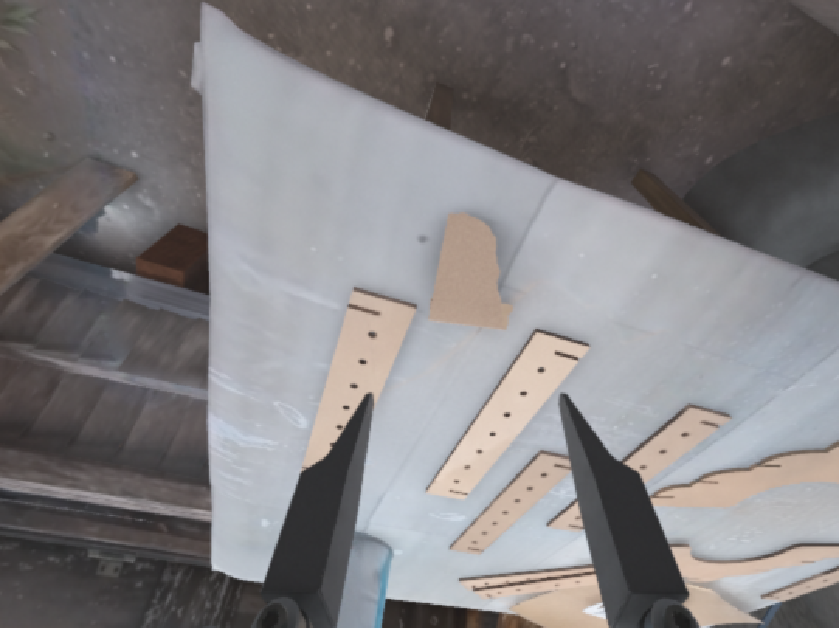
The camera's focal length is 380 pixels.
- left/right distance from the fingertips to the brown holed strip at <655, 450>
In centimetres, please. No need to be exact.
= right by 14
- From the jaws, how far left or right is the point at <337, 431> (centimetres)? No need to be exact.
= left by 9
- Which vertical way does the arm shift, in its camera's picture, to aim straight at the point at <312, 447>?
= down
- What distance is the brown torn paper scrap from the robot's fingertips (centimetres)? No need to be exact.
= 5
- What is the remaining forward travel for the fingers to reach the holed strip at <459, 469> (centimetres)? No need to be exact.
= 8
- What's the approach distance from the fingertips to the brown holed strip at <655, 450> (centimetres)? No need to be exact.
= 8
